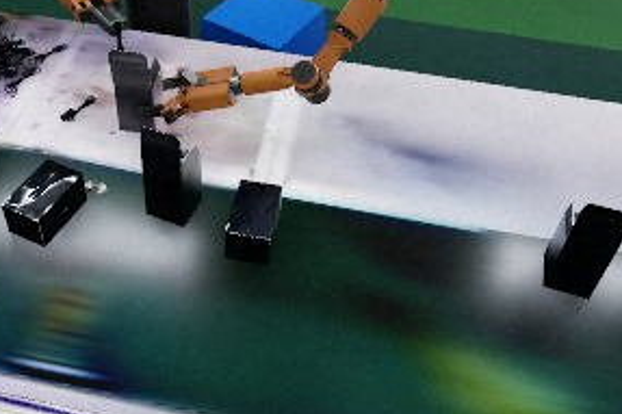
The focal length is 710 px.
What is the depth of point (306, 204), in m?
1.248
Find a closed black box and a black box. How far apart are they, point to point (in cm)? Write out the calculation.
Closed black box: pixel (37, 220), depth ~ 110.2 cm
Black box: pixel (183, 191), depth ~ 113.8 cm
Gap in the image plane ~ 22.5 cm
Depth gap = 113.8 - 110.2 = 3.6 cm
Straight-line distance = sqrt(gap in the image plane**2 + depth gap**2) = sqrt(22.5**2 + 3.6**2) = 22.8 cm
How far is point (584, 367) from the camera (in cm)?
103.9
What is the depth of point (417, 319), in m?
1.084
